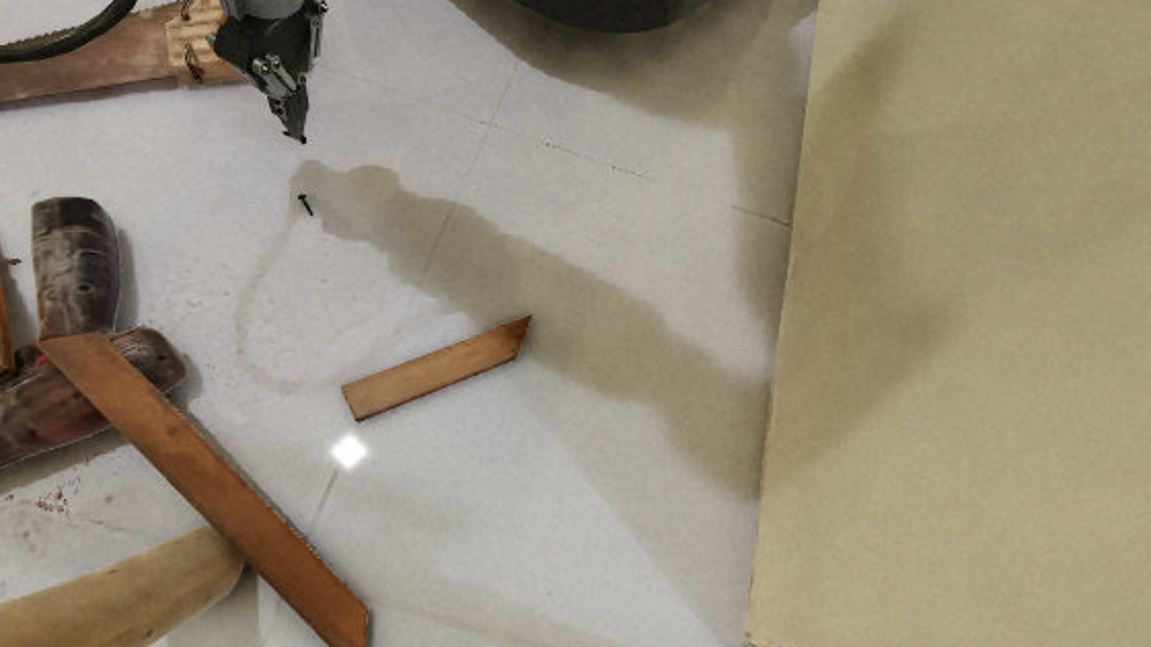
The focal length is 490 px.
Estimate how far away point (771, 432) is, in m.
0.472
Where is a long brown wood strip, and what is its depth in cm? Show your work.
Pixel: (138, 399)
Edges: (67, 337), (365, 643)
Apparent span = √((365 - 67)² + (643 - 337)²) = 427 px
Actual span ≈ 30.5 cm
Distance from the camera = focal length × actual span / apparent span = 490 × 30.5 / 427 = 35.0 cm
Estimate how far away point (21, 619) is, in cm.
21.0
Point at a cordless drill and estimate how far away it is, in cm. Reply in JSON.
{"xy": [48, 417], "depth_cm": 34.4}
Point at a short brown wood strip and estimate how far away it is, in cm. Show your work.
Pixel: (360, 399)
Edges: (349, 404), (523, 338)
Apparent span = √((523 - 349)² + (404 - 338)²) = 186 px
Actual span ≈ 16.4 cm
Distance from the camera = focal length × actual span / apparent span = 490 × 16.4 / 186 = 43.2 cm
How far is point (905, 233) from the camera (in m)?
0.379
